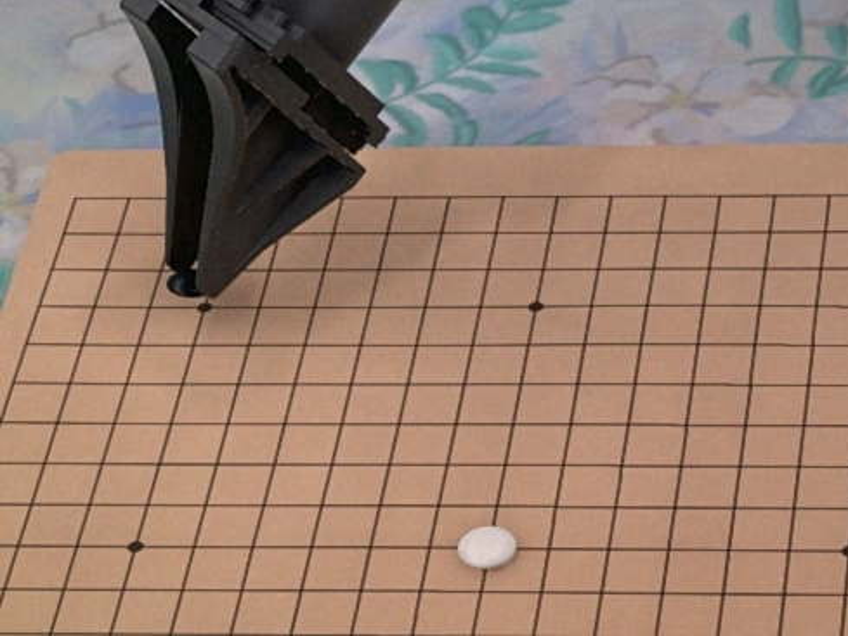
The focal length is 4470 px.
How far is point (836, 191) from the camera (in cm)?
181.6
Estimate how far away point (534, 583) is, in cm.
165.3
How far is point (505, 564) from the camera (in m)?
1.662
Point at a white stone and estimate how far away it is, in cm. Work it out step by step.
Location: (479, 543)
Opposite edges: (457, 547), (516, 547)
Span in pixels = 516 - 457 = 59 px
Real span ~ 2.2 cm
Distance from the camera = focal length * real span / span in pixels = 4470 * 2.2 / 59 = 166.7 cm
